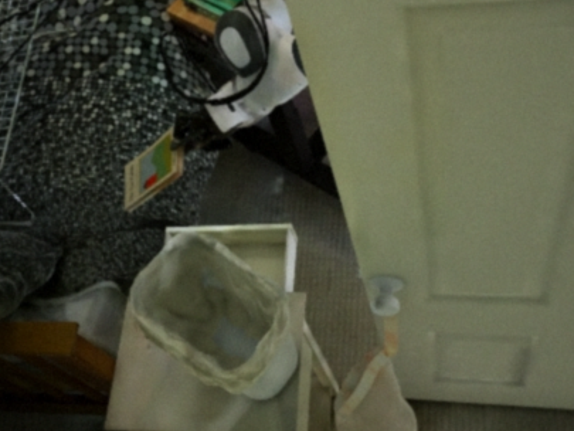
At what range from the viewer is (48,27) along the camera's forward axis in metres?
2.016

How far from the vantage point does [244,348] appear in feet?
4.824

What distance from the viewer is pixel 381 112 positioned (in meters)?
0.882

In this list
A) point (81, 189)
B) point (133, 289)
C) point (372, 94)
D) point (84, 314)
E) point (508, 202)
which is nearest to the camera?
point (372, 94)

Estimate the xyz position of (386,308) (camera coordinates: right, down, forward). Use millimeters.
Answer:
(178, 167, 1282)

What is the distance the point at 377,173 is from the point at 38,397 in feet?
4.040

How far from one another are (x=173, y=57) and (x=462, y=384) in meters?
1.152

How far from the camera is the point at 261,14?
118.9 centimetres

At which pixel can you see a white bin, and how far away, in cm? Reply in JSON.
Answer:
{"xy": [234, 343], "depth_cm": 147.9}

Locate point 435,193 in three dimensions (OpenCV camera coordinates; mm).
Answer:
(216, -32, 1042)

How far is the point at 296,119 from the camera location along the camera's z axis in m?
2.114

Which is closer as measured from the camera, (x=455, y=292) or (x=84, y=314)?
(x=455, y=292)

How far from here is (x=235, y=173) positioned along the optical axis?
2.522 metres

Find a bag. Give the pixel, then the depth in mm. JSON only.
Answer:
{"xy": [357, 401], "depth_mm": 1567}

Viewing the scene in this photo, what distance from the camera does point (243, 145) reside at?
2.574 metres

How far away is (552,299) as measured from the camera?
51.33 inches

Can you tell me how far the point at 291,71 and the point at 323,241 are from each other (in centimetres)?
117.7

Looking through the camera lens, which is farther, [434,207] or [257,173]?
[257,173]

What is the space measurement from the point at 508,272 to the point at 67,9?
1.412 m
